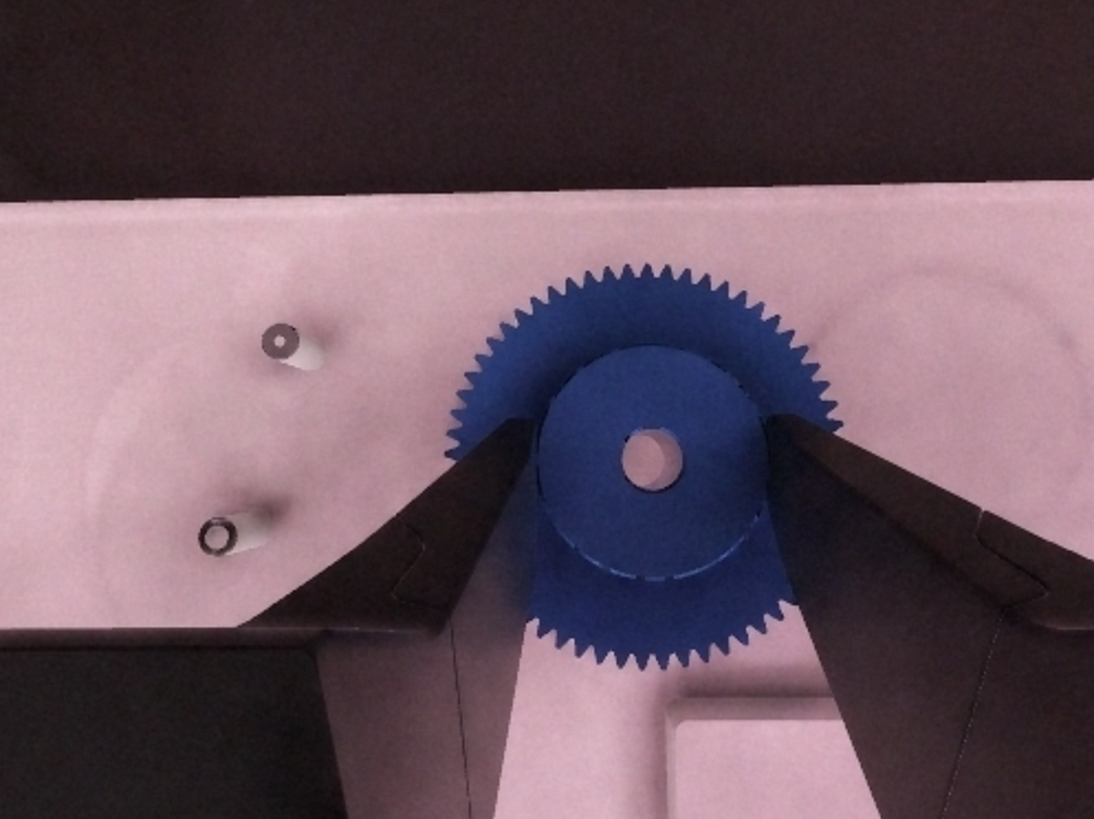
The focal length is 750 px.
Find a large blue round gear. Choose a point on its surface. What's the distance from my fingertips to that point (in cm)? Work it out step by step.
Where the fingertips would meet: at (634, 450), depth ~ 11.1 cm
Large blue round gear: at (602, 366), depth ~ 10.7 cm
Ahead = object depth - fingertip depth = 10.7 - 11.1 = -0.4 cm
Right of the fingertips ~ -0.5 cm
Down from the fingertips ~ -1.2 cm
Straight-line distance = sqrt(ahead**2 + right**2 + down**2) = sqrt((-0.4)**2 + (-0.5)**2 + (-1.2)**2) = 1.4 cm
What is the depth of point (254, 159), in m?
0.183
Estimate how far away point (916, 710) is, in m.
0.070
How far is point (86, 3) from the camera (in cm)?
18.8
